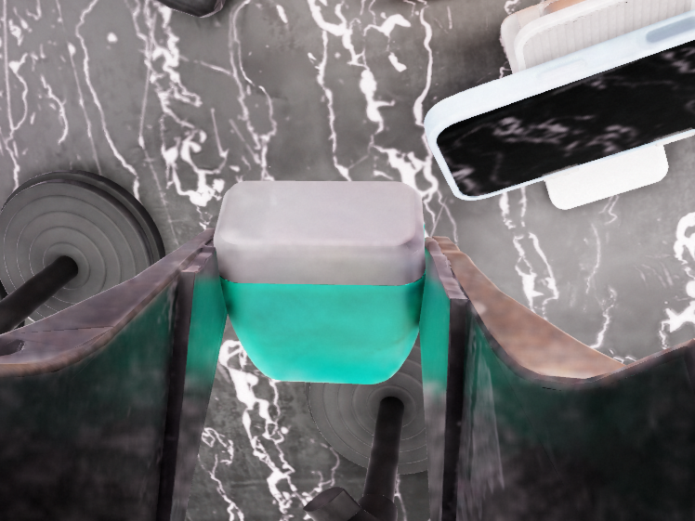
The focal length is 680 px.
(1) distance camera the black phone at [614, 81]
Solution: The camera sees the black phone at [614, 81] at a depth of 26.1 cm.
(2) So how far away from us is the teal grey block at [309, 299] in this picture?
Solution: The distance from the camera to the teal grey block at [309, 299] is 14.2 cm.
(3) Range to the spot at [355, 323]?
Solution: The camera depth at the spot at [355, 323] is 14.7 cm.
(4) Roughly how far is the teal grey block at [309, 299] from the black phone at [614, 81] in the actual scene?
Solution: The teal grey block at [309, 299] and the black phone at [614, 81] sit about 18.0 cm from each other.
